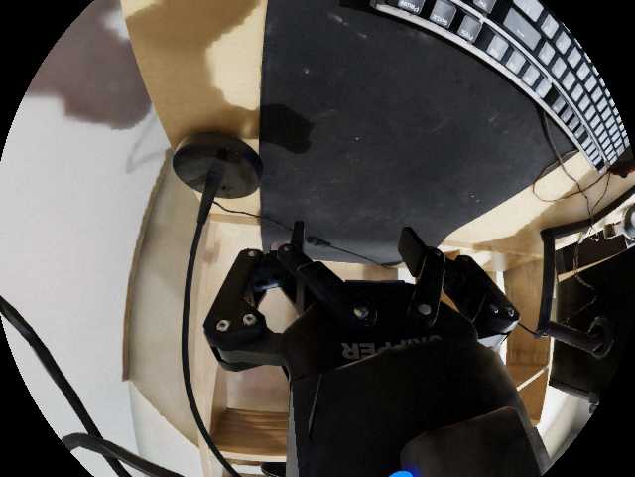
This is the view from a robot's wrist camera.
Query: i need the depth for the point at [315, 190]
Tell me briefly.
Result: Close to 32.0 centimetres.
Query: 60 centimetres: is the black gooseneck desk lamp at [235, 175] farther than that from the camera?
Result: No.
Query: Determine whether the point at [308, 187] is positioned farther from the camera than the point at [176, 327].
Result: No.
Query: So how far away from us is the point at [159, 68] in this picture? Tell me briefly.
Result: About 12.2 centimetres.
